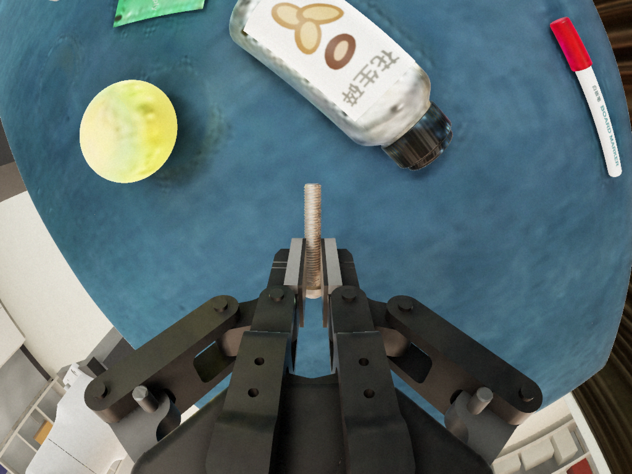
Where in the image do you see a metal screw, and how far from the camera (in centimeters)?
[310,220], 12.4 centimeters

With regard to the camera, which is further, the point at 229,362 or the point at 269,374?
the point at 229,362

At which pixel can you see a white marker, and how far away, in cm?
(597, 100), 11.9 cm

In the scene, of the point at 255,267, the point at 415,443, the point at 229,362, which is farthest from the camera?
the point at 255,267

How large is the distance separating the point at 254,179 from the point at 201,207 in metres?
0.049

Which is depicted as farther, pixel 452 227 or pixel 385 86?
pixel 452 227

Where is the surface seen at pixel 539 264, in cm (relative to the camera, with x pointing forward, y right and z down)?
(19.5, 19.9, 2.5)

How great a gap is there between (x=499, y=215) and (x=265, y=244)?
7.10 inches

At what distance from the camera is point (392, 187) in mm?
182

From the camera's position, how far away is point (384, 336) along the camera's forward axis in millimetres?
86

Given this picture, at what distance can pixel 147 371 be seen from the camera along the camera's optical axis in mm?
61

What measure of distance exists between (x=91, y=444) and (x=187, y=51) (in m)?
0.496

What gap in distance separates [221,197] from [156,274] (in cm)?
10.6

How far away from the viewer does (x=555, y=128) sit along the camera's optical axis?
149 millimetres

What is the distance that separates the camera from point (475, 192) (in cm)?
17.7

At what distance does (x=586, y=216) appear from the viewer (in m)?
0.172

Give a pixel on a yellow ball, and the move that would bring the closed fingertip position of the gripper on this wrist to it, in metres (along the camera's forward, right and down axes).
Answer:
(116,142), offset (-0.010, -0.107, -0.063)

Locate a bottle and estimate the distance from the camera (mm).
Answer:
(336,59), 106 mm

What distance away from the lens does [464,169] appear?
172mm

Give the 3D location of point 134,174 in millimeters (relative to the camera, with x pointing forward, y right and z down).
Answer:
(141, -109, -37)

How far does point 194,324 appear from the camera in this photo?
0.256 feet
